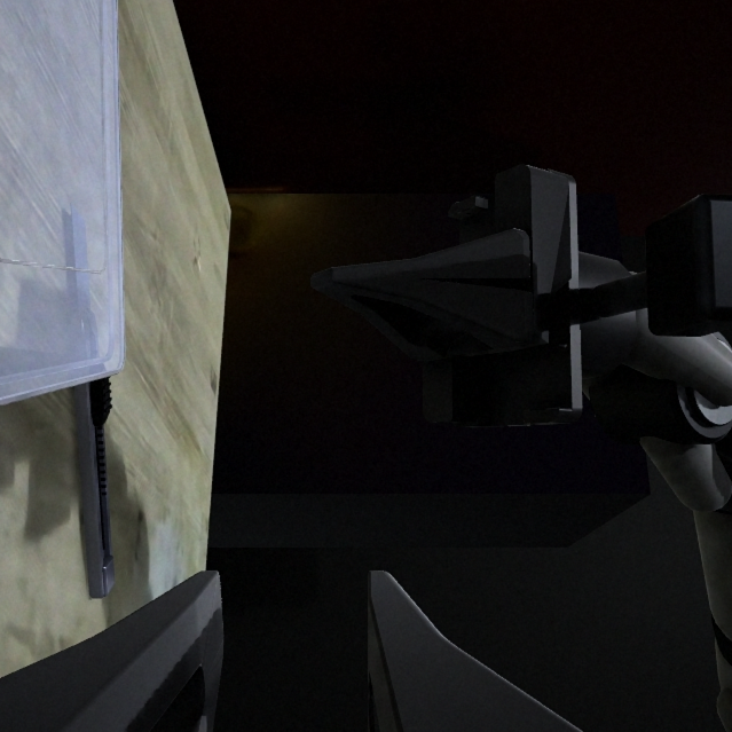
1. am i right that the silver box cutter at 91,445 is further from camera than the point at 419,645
yes
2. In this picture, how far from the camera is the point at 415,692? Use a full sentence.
The point at 415,692 has a depth from the camera of 7.4 cm.
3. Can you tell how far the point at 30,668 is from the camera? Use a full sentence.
From the lens, the point at 30,668 is about 8.0 cm away.
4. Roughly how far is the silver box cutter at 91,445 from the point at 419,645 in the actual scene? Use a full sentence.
The real-world distance between the silver box cutter at 91,445 and the point at 419,645 is approximately 36.5 cm.
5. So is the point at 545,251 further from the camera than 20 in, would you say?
no
